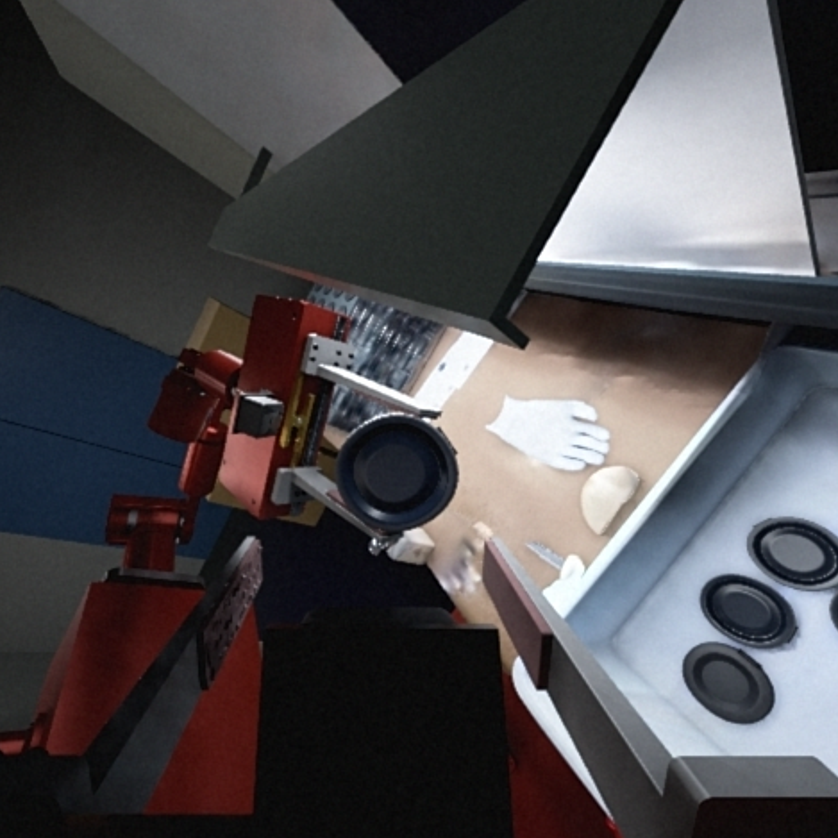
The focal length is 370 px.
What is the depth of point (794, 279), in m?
0.144
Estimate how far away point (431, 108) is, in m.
0.137
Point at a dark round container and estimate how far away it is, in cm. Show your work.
Location: (388, 479)
Edge pixels: (346, 506), (448, 438)
Apparent size = √((448 − 346)² + (506 − 438)²) = 123 px
Actual size ≈ 6.8 cm
Distance = focal length × actual size ÷ apparent size = 370 × 6.8 ÷ 123 = 20.5 cm
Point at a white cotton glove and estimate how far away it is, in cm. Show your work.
Location: (520, 422)
Edge pixels: (486, 428), (609, 438)
Apparent size = √((609 − 486)² + (438 − 428)²) = 123 px
Actual size ≈ 20.1 cm
Distance = focal length × actual size ÷ apparent size = 370 × 20.1 ÷ 123 = 60.5 cm
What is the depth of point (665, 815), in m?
0.064
